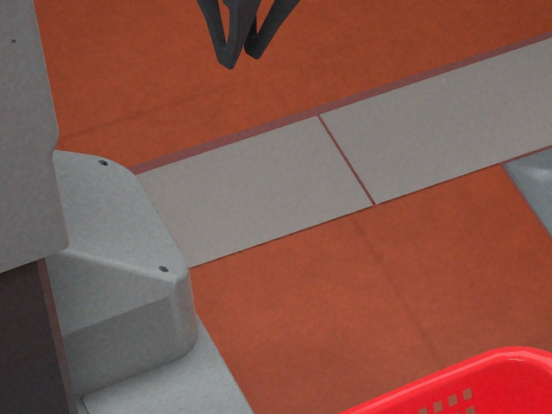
- What's the range from the camera to the point at (x=448, y=161)?
- Its depth is about 9.7 ft.
- Give the depth of the point at (x=421, y=179) relative to the camera.
- 9.7 ft or so.
- how far apart the point at (x=57, y=135) and the point at (x=477, y=9)
- ~4.5 ft
- For the point at (x=374, y=238) and the point at (x=104, y=188), how much farther from the camera is the first?
- My estimate is 1.5 ft.
- From the camera's point of view, which is nearer: the point at (x=477, y=9) or the point at (x=73, y=262)?
- Looks like the point at (x=73, y=262).
- Depth of the point at (x=57, y=135) from the viewer?
- Its depth is about 6.3 ft.
- Give the 3D distance separating the point at (x=73, y=262) and the point at (x=448, y=161).
- Looks like 2.6 ft.
